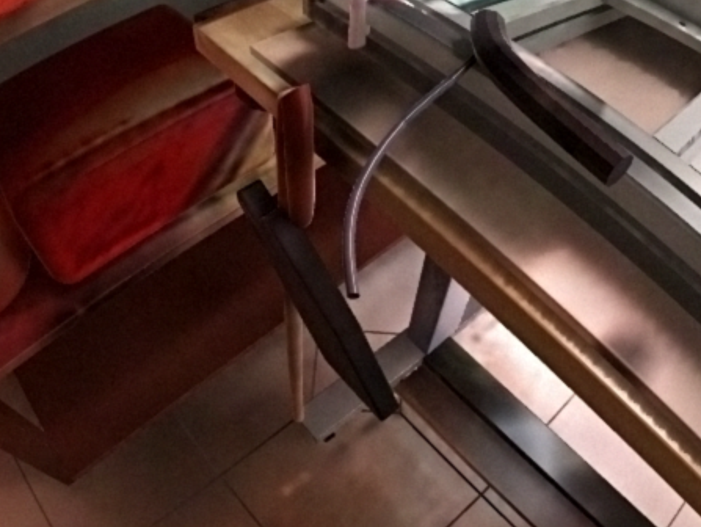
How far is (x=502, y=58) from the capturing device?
0.740 ft

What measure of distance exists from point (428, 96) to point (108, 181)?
1.476ft

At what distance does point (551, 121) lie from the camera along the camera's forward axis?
21.2 cm

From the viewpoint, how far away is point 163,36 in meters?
0.68

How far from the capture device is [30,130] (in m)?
0.57

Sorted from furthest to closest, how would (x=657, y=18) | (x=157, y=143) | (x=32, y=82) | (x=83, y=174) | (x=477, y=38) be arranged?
(x=32, y=82) → (x=157, y=143) → (x=83, y=174) → (x=657, y=18) → (x=477, y=38)

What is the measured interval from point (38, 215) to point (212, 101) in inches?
9.27

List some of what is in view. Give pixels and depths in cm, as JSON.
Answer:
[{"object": "dark red box", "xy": [148, 162], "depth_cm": 58.6}]

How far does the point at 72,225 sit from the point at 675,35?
599 millimetres

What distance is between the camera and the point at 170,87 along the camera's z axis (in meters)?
0.61

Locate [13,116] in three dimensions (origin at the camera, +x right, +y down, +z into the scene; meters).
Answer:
(-0.426, -0.185, 0.587)

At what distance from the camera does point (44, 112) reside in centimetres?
59.0

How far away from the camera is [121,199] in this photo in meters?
0.59

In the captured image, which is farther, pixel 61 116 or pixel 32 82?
pixel 32 82

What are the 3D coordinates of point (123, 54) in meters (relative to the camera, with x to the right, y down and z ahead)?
(-0.306, -0.279, 0.656)

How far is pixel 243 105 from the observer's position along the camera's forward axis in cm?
63.4

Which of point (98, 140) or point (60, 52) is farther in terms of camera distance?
point (60, 52)

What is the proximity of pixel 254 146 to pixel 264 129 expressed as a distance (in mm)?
26
